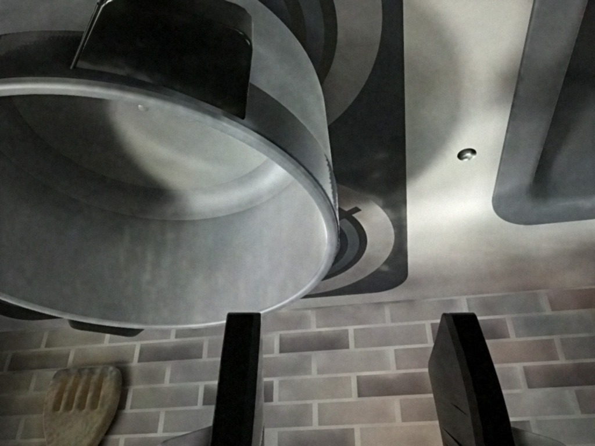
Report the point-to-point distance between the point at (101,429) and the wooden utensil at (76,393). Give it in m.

~0.029 m.

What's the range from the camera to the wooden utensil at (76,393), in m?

~0.318 m.

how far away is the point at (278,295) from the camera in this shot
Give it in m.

~0.187 m.

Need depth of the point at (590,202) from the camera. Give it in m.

~0.233 m.

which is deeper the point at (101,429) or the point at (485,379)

The point at (101,429).

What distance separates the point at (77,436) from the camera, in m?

~0.303 m.

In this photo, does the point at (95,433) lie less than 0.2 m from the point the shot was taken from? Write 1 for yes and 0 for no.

0

